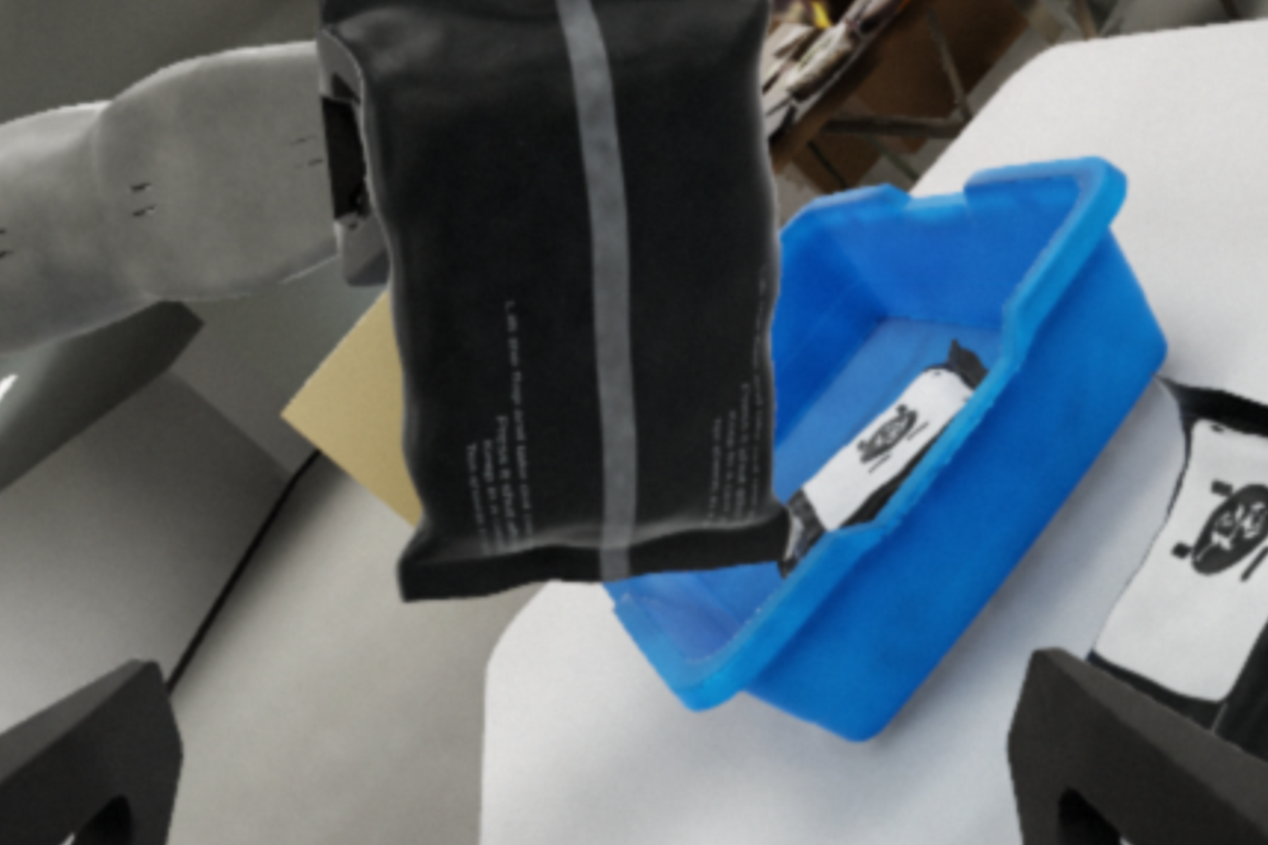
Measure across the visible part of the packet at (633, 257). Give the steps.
Actual size: about 7.1 cm
Edges: (387, 288), (779, 239)
Size in the image = sqrt((779 - 387)^2 + (288 - 239)^2) = 395 px
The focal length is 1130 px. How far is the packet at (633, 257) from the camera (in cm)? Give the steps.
Distance from the camera = focal length * actual size / size in the image = 1130 * 7.1 / 395 = 20.3 cm
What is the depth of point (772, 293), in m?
0.21
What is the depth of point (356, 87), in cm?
22.9
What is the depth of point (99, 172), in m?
0.41
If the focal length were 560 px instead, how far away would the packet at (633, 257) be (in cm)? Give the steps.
Distance from the camera = focal length * actual size / size in the image = 560 * 7.1 / 395 = 10.1 cm
